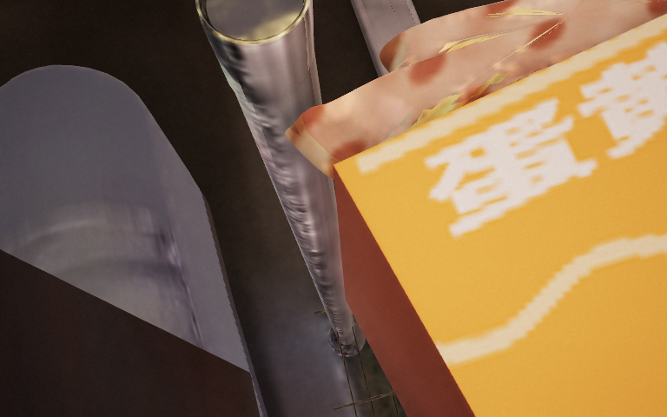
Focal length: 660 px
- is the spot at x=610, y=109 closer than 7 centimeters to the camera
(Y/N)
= N
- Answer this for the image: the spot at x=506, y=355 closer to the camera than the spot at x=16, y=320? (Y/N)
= N
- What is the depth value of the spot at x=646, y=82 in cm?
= 14.8
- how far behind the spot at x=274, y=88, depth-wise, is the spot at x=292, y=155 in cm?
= 4.2
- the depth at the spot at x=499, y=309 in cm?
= 13.3
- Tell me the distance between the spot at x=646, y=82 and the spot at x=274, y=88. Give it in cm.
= 8.7
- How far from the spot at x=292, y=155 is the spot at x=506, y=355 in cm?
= 10.2
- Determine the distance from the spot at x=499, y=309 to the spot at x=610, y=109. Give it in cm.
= 5.2
